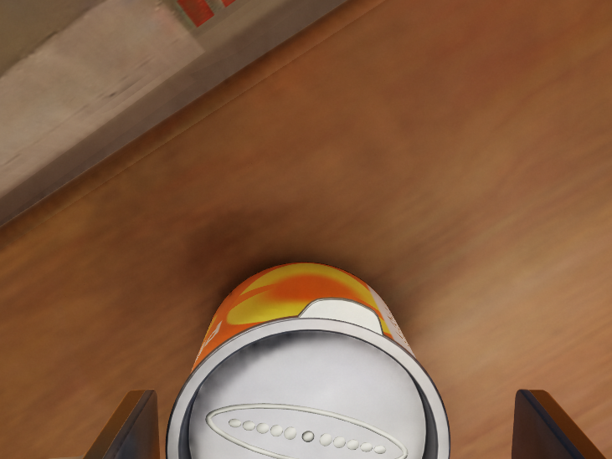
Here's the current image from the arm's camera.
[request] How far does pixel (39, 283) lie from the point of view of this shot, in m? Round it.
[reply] 0.18
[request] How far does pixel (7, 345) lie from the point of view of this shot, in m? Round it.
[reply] 0.18
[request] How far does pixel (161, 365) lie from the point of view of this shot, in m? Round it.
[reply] 0.19
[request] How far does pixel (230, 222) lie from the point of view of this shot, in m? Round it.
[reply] 0.18
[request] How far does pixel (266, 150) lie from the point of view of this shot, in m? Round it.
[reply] 0.18
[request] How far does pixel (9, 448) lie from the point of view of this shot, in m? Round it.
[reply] 0.19
